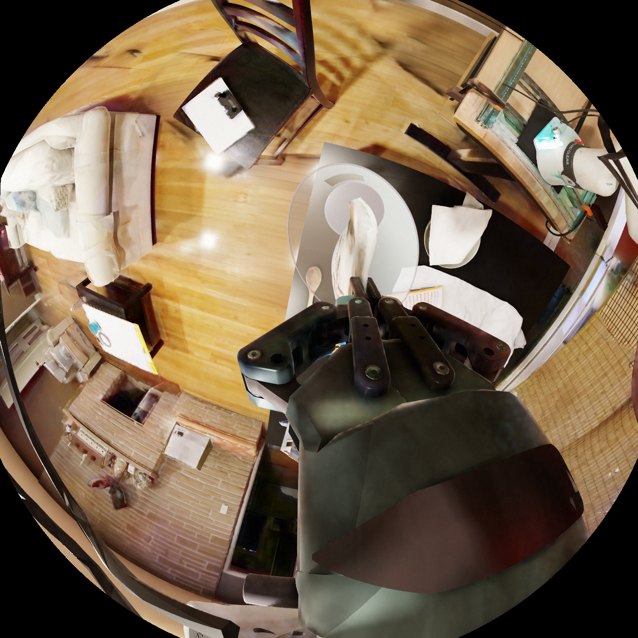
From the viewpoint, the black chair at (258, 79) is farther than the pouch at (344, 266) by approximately 349mm.
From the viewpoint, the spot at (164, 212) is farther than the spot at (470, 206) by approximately 934mm.
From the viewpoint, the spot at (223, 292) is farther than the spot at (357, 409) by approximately 1671mm.
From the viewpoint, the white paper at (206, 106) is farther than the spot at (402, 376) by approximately 549mm.
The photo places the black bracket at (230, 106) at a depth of 622mm.
